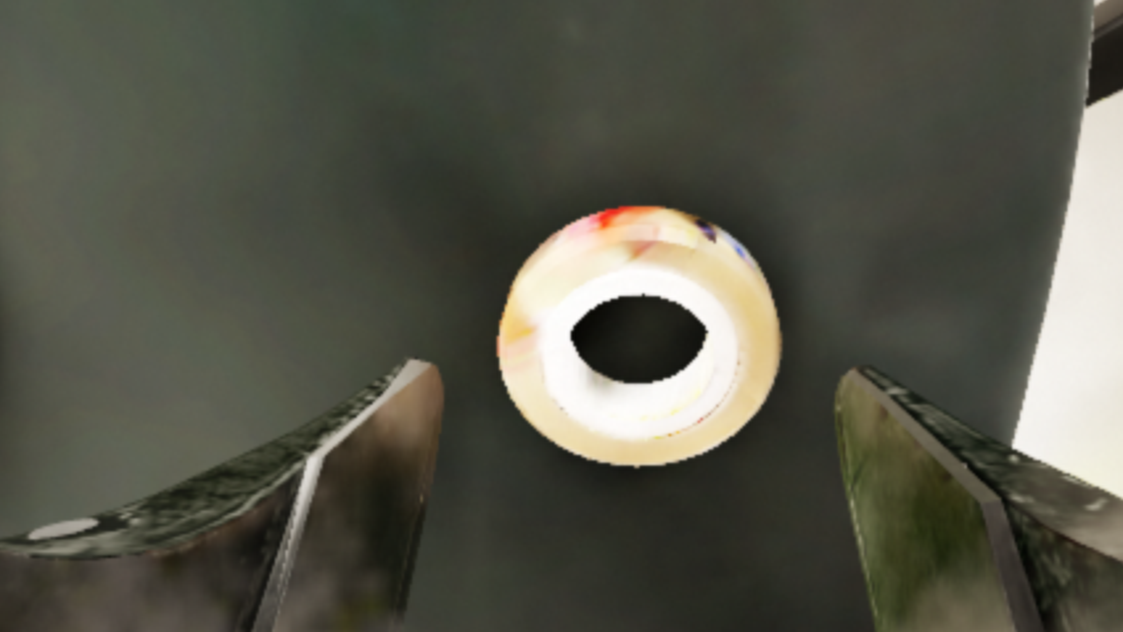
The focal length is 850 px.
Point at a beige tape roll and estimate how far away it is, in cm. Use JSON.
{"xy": [704, 255], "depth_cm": 14.2}
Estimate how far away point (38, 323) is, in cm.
17.2
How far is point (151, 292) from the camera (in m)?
0.169
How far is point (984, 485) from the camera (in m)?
0.093
